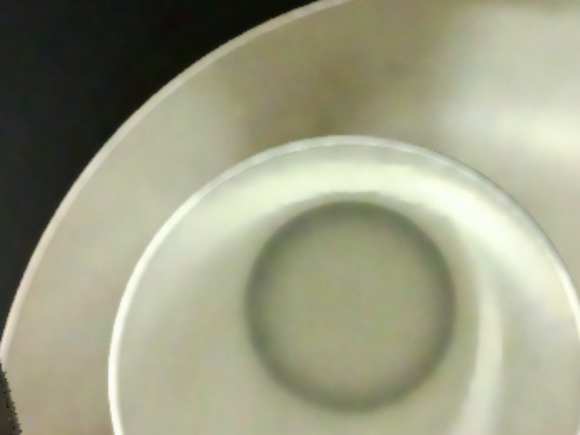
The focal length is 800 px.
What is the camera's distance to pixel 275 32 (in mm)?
165

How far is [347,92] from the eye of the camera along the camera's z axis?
19.8 cm

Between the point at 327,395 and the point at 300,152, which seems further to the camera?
the point at 327,395

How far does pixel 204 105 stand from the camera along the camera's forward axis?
178mm

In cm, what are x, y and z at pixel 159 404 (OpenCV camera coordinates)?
(-2.3, 3.3, 14.4)

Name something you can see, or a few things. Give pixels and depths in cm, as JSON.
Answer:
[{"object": "white cup", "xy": [277, 387], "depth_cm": 20.4}]

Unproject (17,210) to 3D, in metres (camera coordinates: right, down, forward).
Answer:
(-0.073, -0.002, 0.220)

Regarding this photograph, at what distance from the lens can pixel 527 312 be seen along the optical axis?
14.7 centimetres

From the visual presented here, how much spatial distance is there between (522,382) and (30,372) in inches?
4.09

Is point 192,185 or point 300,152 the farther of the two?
point 192,185

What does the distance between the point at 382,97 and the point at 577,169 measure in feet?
0.179

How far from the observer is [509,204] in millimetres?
123

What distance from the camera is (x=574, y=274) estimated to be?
0.206 m

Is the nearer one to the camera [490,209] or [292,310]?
[490,209]

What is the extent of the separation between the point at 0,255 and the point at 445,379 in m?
0.122

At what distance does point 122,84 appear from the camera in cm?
21.7

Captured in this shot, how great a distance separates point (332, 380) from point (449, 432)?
0.043m

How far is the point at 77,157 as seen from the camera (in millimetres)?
218
